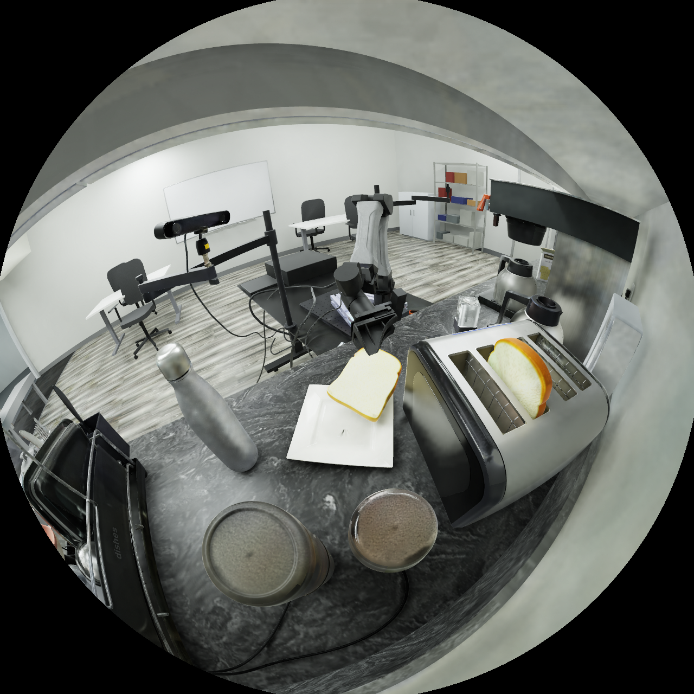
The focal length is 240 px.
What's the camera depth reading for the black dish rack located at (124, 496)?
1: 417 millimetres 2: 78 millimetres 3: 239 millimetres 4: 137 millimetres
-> 3
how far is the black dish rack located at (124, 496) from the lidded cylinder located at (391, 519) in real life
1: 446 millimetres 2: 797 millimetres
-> 1
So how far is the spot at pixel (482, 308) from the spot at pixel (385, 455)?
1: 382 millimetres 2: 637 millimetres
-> 2
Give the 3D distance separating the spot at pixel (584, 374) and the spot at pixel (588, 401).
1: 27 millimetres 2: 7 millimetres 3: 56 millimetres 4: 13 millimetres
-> 3
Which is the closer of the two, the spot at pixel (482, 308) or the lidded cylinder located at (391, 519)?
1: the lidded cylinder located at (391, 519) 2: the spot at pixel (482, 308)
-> 1
